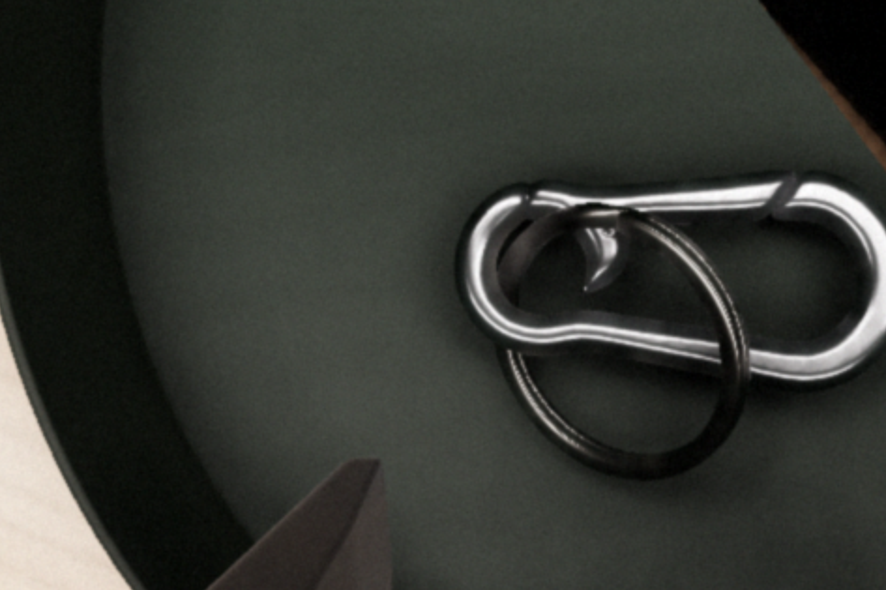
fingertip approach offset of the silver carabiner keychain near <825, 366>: 1.3 in
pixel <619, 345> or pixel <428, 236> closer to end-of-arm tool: pixel <619, 345>
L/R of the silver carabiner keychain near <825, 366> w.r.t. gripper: right
